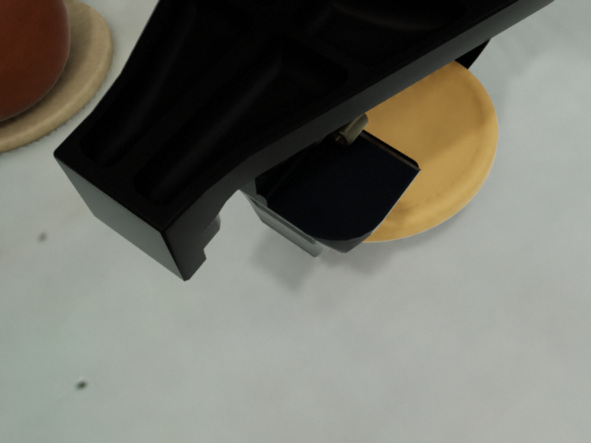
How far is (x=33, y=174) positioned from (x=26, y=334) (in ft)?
0.257

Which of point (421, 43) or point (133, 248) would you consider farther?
point (133, 248)

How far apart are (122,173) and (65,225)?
18.5 centimetres

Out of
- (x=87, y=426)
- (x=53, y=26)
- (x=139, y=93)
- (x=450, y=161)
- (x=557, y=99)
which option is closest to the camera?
(x=139, y=93)

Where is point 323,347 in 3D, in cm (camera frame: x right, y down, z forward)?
(0.9, 4.1, 20.2)

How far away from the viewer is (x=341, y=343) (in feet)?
0.659

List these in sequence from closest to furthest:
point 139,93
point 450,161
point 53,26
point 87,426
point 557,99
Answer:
1. point 139,93
2. point 450,161
3. point 87,426
4. point 557,99
5. point 53,26

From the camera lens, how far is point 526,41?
0.259 metres

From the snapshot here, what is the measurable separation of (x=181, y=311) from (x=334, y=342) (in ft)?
0.186

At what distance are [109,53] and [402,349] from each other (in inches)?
8.01

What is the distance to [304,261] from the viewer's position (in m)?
0.221

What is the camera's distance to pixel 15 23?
24.9cm

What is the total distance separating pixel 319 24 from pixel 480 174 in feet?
0.287

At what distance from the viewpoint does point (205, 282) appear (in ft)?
0.735

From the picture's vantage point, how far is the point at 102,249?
242 mm

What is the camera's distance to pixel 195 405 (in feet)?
0.654

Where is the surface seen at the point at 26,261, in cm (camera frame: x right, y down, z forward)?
(-10.6, 1.6, 24.6)

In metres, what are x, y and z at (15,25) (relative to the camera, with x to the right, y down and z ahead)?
(-0.112, -0.078, 0.249)

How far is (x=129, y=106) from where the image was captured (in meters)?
0.089

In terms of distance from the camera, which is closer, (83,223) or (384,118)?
(384,118)

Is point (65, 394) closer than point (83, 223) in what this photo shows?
Yes

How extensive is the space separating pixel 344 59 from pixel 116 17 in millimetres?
270

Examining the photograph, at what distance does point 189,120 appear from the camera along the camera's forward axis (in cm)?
8.5
